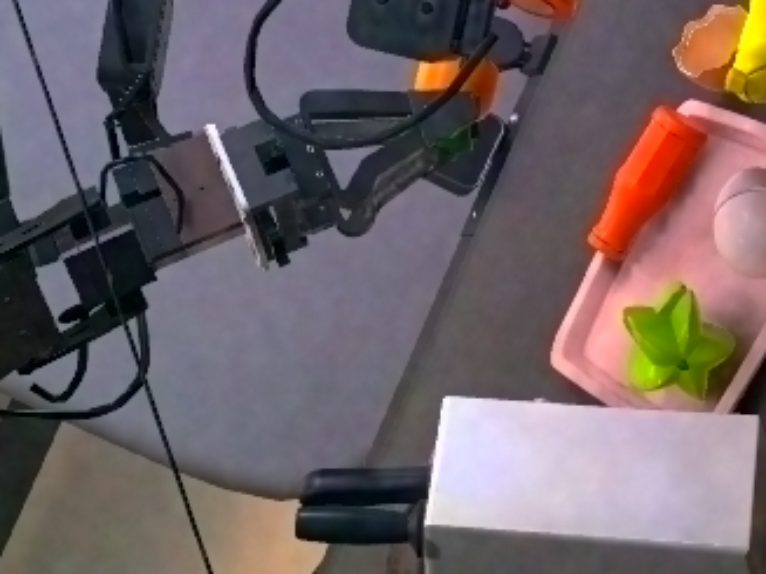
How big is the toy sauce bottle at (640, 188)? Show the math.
True size ≈ 7.8 cm
Opposite edges: (601, 252), (686, 117)
Apparent size = √((686 - 601)² + (252 - 117)²) = 160 px
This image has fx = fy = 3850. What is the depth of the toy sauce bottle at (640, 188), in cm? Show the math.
Depth = focal length × true size / apparent size = 3850 × 7.8 / 160 = 187.7 cm
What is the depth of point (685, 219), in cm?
185.2
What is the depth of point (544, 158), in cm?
205.2
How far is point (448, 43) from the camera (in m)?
1.603
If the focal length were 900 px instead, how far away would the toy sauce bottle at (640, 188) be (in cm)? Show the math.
Depth = focal length × true size / apparent size = 900 × 7.8 / 160 = 43.9 cm
